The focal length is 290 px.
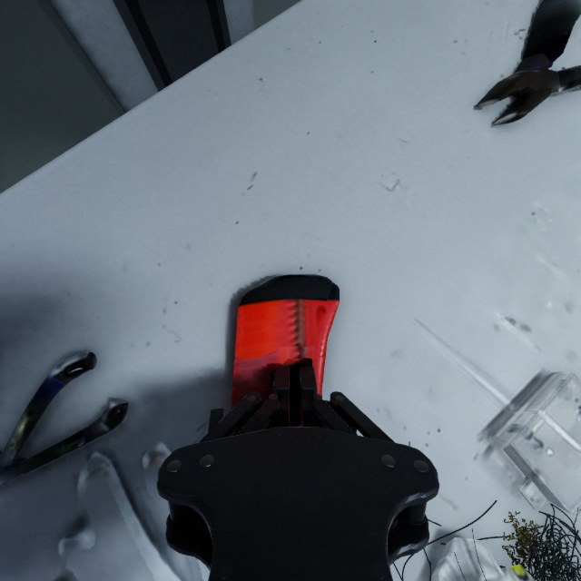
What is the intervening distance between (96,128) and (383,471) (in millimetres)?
1394

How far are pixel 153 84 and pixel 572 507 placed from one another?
492 millimetres

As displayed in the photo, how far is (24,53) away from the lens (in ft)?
3.693

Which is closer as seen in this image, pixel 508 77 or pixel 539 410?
pixel 539 410

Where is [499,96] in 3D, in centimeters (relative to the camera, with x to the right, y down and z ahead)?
(15.8, -14.6, 21.6)

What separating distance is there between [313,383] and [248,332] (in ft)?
0.166

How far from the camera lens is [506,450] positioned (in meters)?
0.174

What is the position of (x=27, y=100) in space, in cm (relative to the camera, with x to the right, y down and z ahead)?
(-99.6, -72.0, 108.4)

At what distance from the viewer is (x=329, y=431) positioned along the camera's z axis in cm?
10.7

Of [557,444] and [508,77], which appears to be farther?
[508,77]

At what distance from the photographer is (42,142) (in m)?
1.049

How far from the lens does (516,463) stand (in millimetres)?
173

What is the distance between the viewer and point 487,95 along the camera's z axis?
22.4 centimetres

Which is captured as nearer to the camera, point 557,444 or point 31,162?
point 557,444

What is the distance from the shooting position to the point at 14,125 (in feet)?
3.483

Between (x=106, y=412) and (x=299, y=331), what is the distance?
122 mm

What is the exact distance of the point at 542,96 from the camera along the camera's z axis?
215mm

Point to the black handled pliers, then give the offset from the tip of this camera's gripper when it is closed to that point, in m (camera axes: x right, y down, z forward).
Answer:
[545, 38], offset (0.199, -0.249, 0.064)

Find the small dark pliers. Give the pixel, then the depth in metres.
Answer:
(49, 388), 0.171 metres
